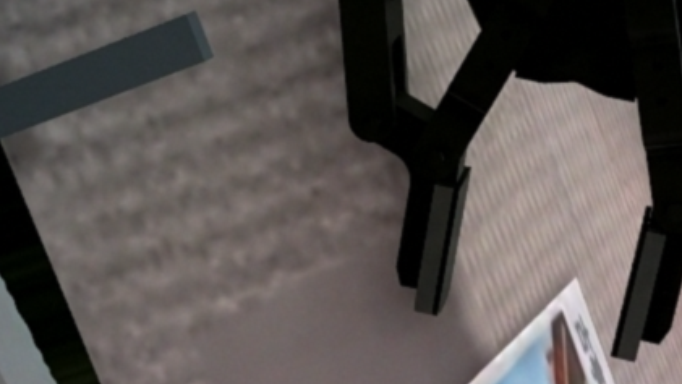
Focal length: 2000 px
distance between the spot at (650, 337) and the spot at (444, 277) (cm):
6
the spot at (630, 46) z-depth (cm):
49
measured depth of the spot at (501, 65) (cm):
50
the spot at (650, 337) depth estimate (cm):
53
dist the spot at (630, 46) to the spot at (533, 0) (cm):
3
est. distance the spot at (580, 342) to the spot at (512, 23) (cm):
17
